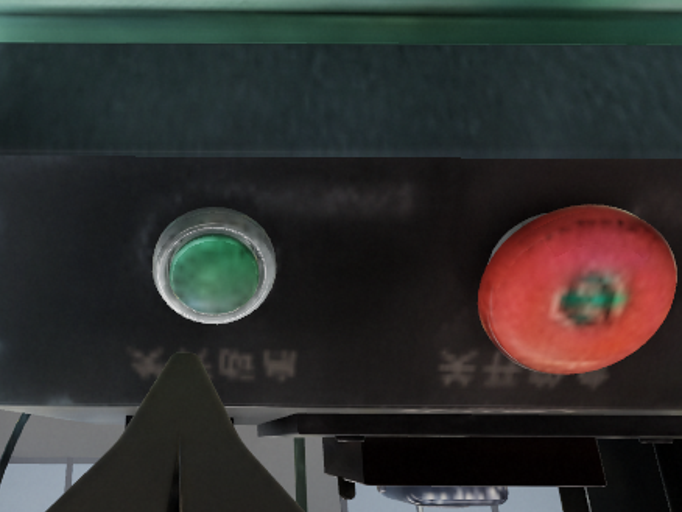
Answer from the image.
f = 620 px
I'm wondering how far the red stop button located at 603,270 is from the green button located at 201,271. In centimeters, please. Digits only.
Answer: 8.3
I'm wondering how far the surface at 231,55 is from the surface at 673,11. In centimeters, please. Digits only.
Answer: 10.7
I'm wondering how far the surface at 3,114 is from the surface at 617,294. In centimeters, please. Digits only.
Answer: 13.7
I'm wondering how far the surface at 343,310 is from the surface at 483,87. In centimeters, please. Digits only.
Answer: 6.1
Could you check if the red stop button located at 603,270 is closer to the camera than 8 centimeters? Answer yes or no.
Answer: No
